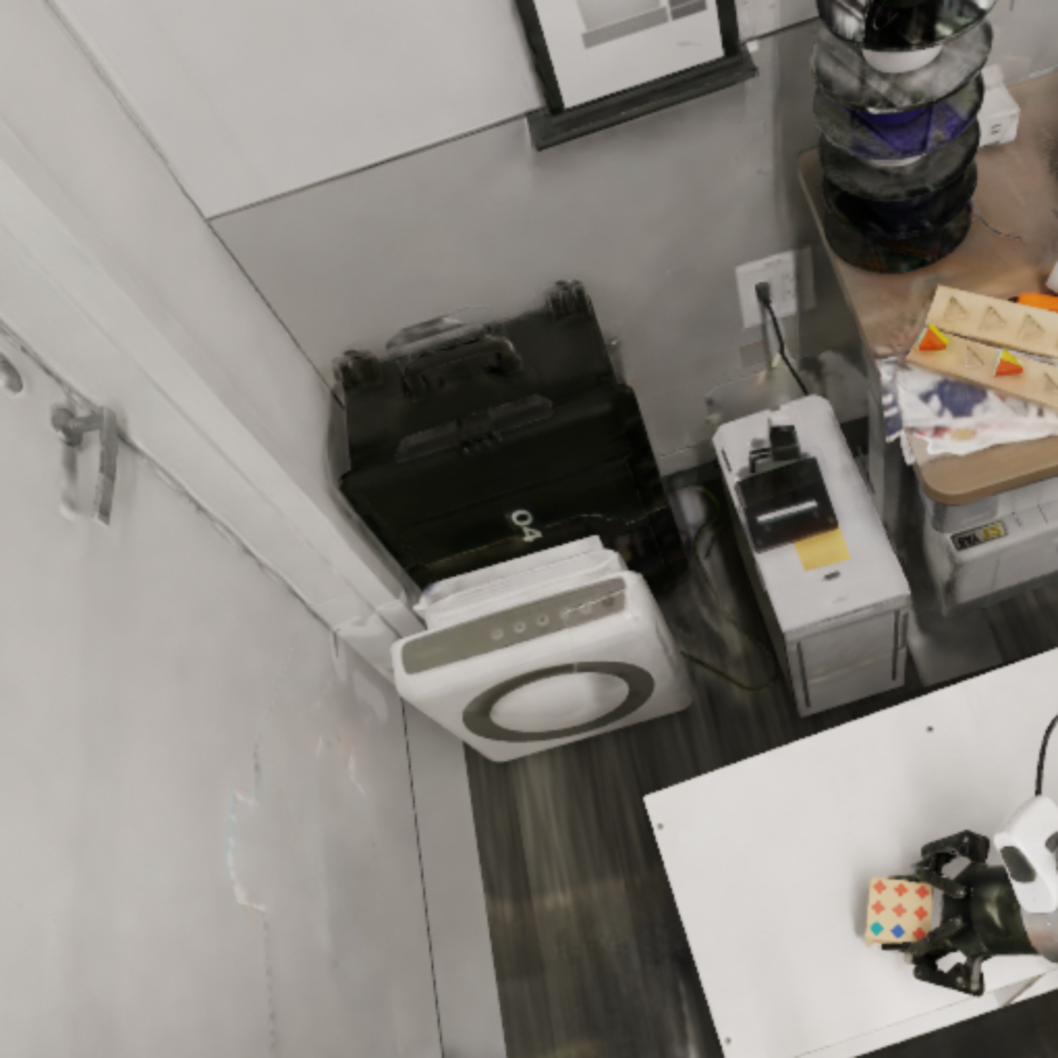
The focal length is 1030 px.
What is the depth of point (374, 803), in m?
1.813
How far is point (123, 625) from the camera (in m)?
1.212
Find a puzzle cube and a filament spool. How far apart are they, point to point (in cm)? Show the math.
Puzzle cube: at (893, 922), depth ≈ 94.8 cm
Filament spool: at (922, 65), depth ≈ 117.5 cm
Difference in the image plane ≈ 92.4 cm
Depth difference = 117.5 - 94.8 = 22.7 cm
Distance = √(difference in the image plane² + depth difference²) = √(92.4² + 22.7²) = 95.1 cm
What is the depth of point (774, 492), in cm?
172.3
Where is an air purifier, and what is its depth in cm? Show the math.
Position in the image: (548, 615)
Edges: (398, 692), (661, 616)
Size in pixels = √((661 - 398)² + (692 - 616)²) = 274 px
Real size ≈ 43.7 cm
Distance from the camera = focal length · real size / size in pixels = 1030 · 43.7 / 274 = 164.3 cm
